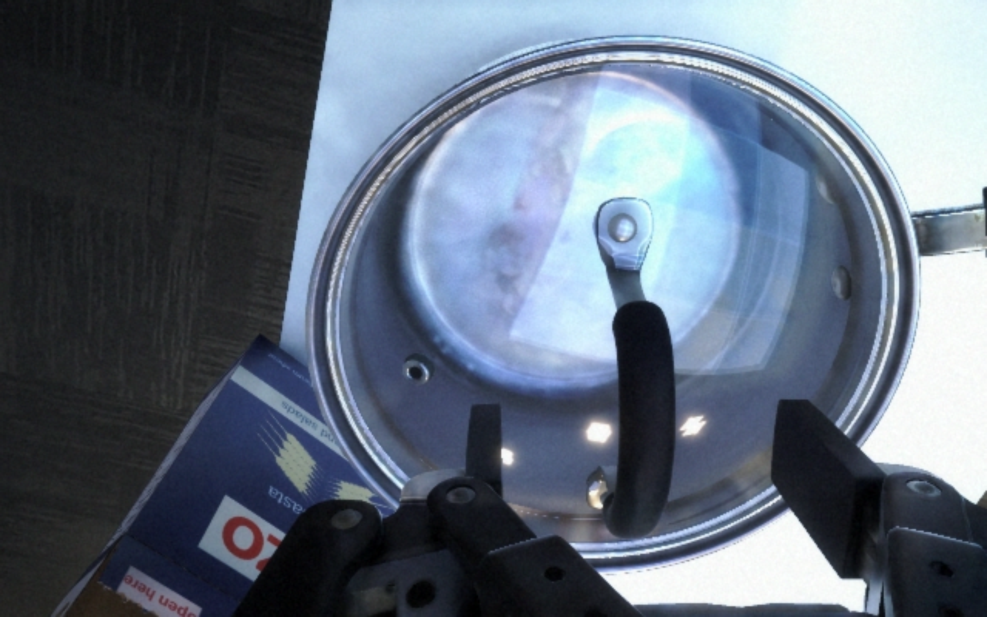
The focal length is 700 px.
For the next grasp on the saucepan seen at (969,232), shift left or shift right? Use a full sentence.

The saucepan seen at (969,232) is positioned to the gripper's right.

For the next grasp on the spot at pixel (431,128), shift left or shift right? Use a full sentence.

The spot at pixel (431,128) is positioned to the gripper's left.

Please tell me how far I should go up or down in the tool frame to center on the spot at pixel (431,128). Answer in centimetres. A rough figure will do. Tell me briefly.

Move 7 centimetres up.

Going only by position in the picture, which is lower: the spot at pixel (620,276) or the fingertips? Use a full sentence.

The fingertips are lower in the picture.

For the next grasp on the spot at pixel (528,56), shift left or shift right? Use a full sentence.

The spot at pixel (528,56) is positioned to the gripper's left.

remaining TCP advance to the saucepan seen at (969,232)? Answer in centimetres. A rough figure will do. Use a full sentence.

The remaining forward travel before the fingers are even with the saucepan seen at (969,232) is 4 centimetres.

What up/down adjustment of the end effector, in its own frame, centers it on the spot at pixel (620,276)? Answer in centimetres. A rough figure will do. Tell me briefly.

You'd move 3 centimetres up.

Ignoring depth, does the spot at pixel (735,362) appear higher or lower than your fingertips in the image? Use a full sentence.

The spot at pixel (735,362) is higher in the image.

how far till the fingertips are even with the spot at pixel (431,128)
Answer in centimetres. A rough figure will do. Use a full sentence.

The gripper's remaining advance to be level with the spot at pixel (431,128) is 3 centimetres.

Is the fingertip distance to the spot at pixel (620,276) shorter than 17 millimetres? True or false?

False

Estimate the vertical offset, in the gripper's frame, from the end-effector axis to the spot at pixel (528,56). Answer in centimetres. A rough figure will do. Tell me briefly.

The gripper should go 9 centimetres up.

